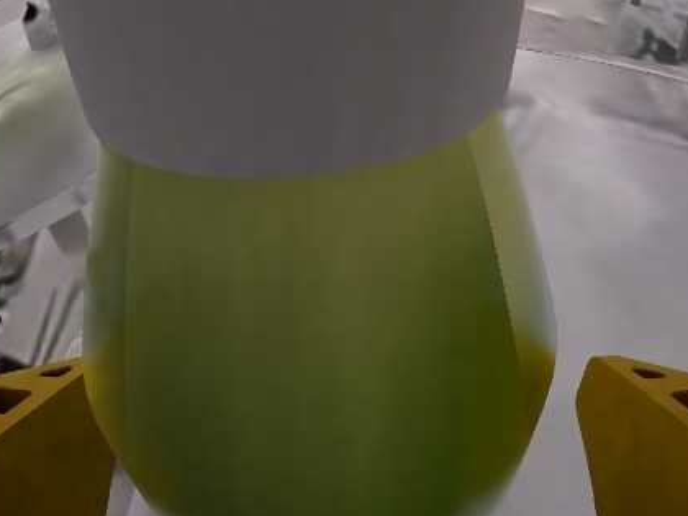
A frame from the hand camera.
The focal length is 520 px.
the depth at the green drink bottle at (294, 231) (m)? approx. 0.029 m
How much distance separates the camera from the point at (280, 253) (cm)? approx. 3.0 cm
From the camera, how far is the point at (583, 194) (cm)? approx. 33.1 cm
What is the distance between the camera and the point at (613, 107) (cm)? approx. 41.5 cm
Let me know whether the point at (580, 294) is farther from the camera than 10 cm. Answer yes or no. yes
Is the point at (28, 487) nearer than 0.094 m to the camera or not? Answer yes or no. yes
